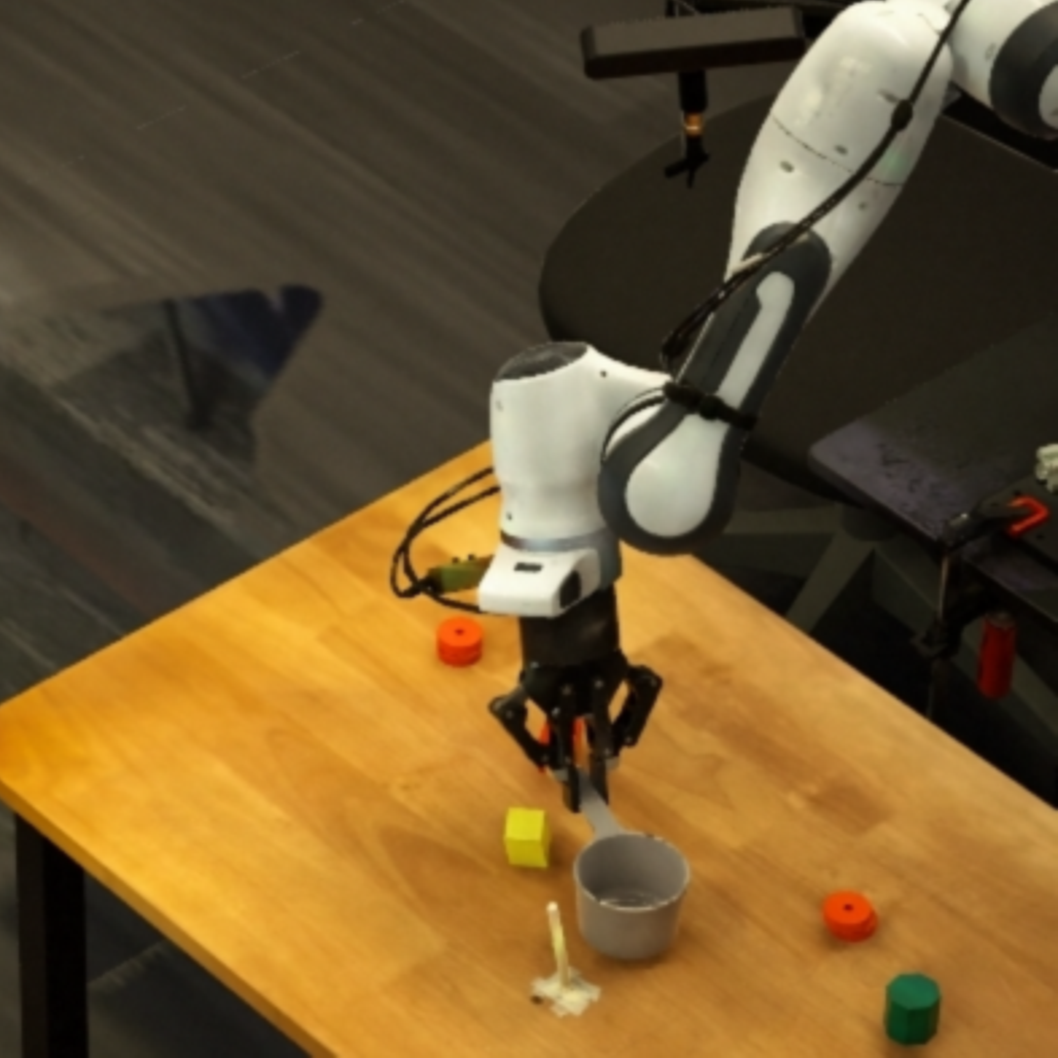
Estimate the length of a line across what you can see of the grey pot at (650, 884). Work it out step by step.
True size ≈ 8.6 cm
Opposite edges: (573, 862), (689, 865)
Apparent size = sqrt((689 - 573)^2 + (865 - 862)^2) = 116 px
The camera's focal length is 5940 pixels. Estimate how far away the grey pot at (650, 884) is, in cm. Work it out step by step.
Depth = focal length * true size / apparent size = 5940 * 8.6 / 116 = 440.4 cm
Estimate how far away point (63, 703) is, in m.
4.657
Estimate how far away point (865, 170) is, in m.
4.136
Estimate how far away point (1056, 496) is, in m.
4.747
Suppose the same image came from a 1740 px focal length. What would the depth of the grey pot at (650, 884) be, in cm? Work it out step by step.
Depth = focal length * true size / apparent size = 1740 * 8.6 / 116 = 129.0 cm
